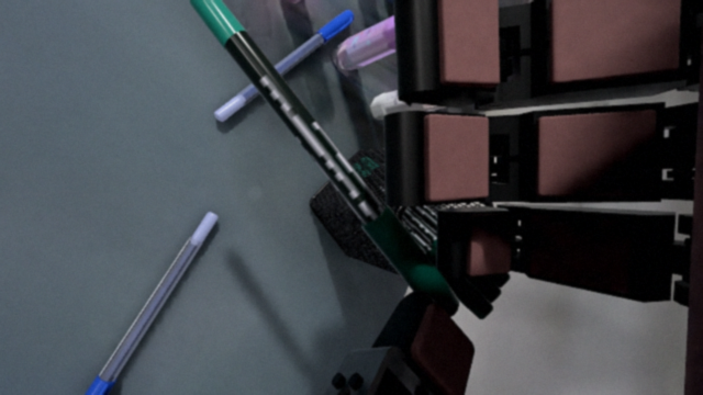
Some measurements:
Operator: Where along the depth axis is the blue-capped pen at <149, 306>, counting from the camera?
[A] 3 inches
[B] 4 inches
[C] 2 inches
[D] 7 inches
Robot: D
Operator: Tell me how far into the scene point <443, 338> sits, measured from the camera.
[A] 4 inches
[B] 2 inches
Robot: A
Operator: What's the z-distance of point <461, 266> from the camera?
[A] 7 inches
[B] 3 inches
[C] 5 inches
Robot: C
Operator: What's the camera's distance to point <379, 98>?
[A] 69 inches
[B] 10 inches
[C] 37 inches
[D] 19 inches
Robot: B
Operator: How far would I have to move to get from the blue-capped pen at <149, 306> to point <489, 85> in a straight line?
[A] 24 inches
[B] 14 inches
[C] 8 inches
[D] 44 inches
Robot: C
